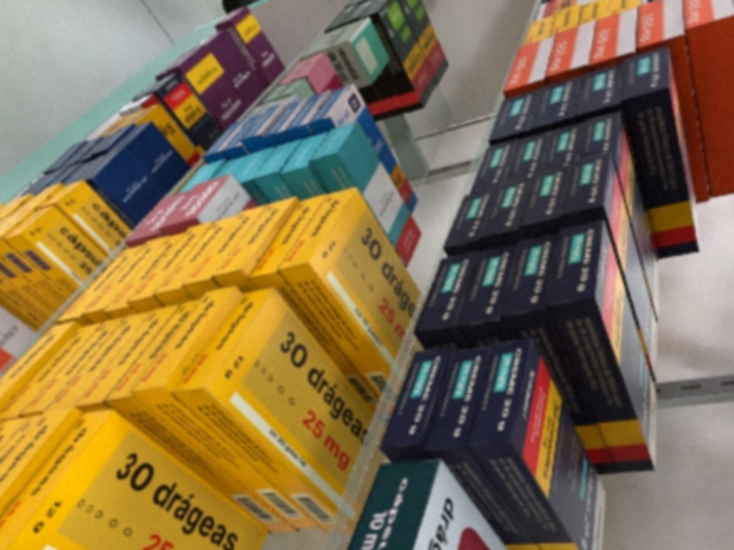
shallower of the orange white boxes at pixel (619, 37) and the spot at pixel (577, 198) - The spot at pixel (577, 198)
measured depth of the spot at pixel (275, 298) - 15.0in
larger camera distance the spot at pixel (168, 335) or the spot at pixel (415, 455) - The spot at pixel (168, 335)
